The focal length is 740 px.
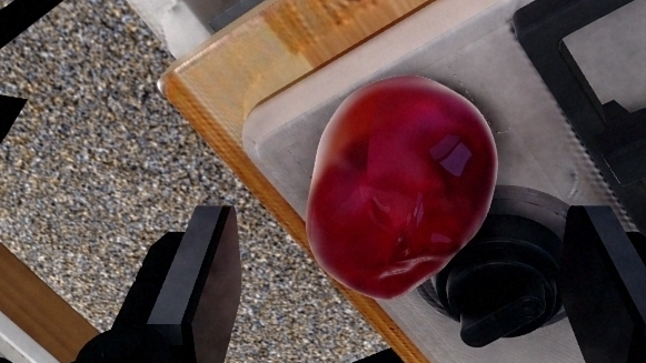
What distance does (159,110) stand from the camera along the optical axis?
0.853 metres

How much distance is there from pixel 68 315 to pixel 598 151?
212 mm

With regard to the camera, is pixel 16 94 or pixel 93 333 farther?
pixel 16 94

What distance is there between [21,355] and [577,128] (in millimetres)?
203

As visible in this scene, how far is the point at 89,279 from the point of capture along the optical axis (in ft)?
3.397

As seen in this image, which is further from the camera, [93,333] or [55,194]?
[55,194]

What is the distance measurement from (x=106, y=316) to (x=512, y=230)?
0.976 m

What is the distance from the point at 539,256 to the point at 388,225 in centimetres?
5.5

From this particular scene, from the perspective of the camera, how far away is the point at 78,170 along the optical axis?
92.7cm

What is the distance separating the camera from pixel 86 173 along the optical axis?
0.928m

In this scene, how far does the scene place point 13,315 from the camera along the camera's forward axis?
273mm

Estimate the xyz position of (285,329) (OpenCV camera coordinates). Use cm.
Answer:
(-5.0, 19.9, 102.3)

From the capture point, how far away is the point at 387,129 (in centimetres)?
15.2

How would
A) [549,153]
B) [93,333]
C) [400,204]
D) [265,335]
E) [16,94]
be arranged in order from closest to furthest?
[400,204]
[549,153]
[93,333]
[16,94]
[265,335]

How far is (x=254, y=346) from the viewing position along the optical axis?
3.461ft

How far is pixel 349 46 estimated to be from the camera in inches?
7.11

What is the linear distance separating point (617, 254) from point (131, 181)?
0.847m

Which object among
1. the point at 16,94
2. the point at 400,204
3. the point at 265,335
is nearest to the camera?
the point at 400,204

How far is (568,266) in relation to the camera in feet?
0.465

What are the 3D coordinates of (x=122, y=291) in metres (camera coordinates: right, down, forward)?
(-0.270, 0.148, 1.037)

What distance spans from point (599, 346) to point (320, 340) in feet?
3.018

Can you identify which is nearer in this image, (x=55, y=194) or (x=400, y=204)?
(x=400, y=204)

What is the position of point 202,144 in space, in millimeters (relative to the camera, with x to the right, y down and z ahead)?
(-138, -43, 870)
